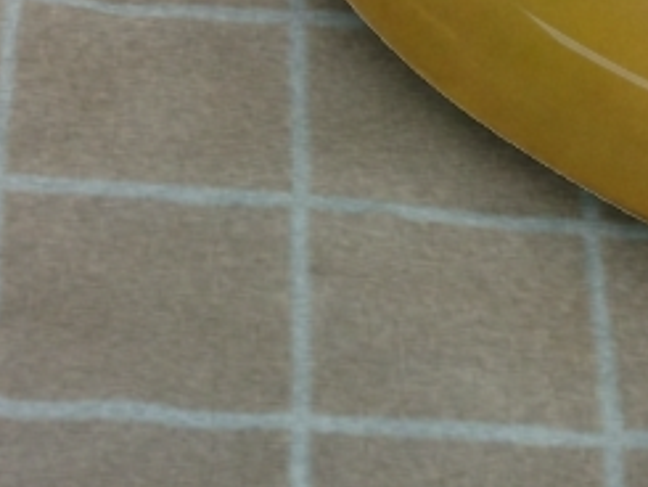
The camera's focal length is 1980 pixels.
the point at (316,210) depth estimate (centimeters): 31.3
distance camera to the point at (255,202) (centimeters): 31.3
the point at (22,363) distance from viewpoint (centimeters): 29.3
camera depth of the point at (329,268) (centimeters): 30.8
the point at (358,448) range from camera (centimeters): 29.2
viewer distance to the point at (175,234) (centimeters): 30.9
